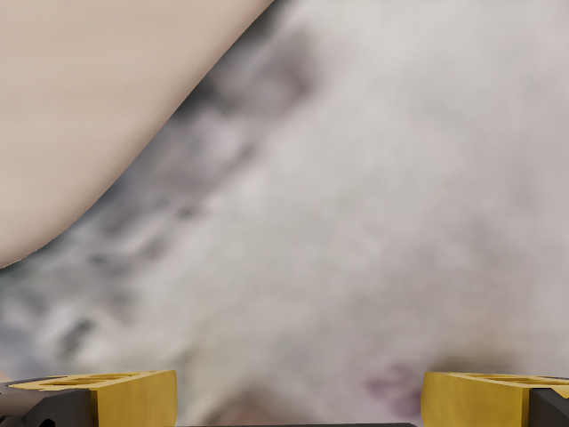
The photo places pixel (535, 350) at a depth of 0.116 m.
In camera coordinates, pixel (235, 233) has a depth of 0.126 m.
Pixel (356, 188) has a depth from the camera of 0.124 m.
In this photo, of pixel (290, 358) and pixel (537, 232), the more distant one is pixel (290, 358).
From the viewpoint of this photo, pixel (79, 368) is 0.134 m away.
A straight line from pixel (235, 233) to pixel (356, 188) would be 0.037 m long.
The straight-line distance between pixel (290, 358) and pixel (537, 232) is 0.078 m.
